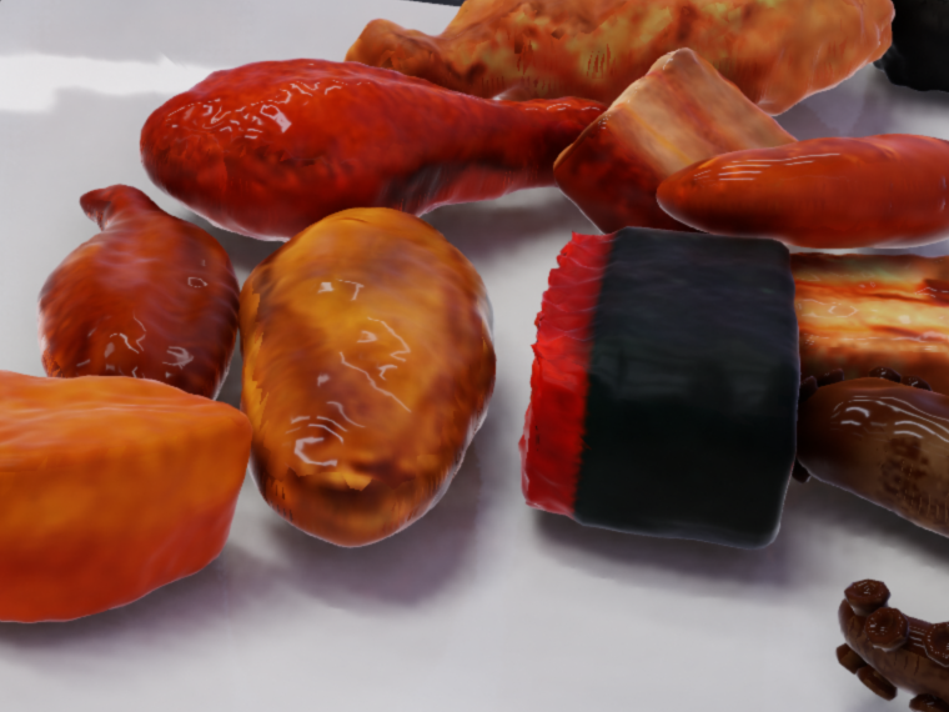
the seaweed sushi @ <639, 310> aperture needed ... 3 cm
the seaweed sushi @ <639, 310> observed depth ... 15 cm
